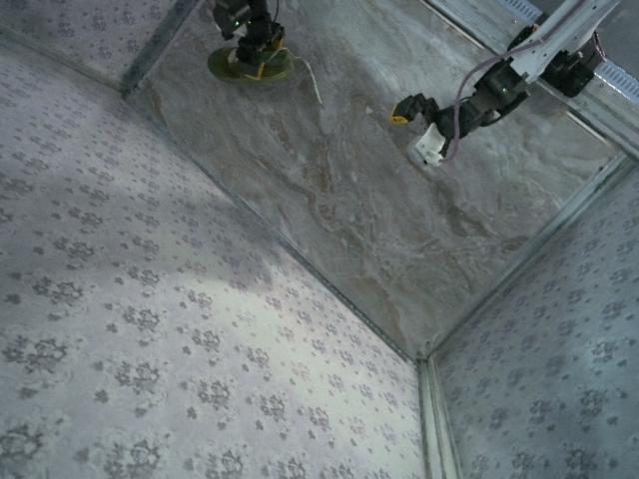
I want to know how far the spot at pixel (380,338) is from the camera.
42.1 inches, roughly.
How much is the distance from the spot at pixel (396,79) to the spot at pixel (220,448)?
About 37.7 inches.
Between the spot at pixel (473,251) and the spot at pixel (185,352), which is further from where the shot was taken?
The spot at pixel (473,251) is the farther one.
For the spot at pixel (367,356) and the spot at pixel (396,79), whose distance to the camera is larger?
The spot at pixel (396,79) sits farther back.
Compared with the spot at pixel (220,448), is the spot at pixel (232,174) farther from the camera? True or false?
true
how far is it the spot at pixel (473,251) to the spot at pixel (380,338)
Straight line: 13.0 inches.
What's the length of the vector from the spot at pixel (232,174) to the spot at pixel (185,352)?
Approximately 30.4 inches.
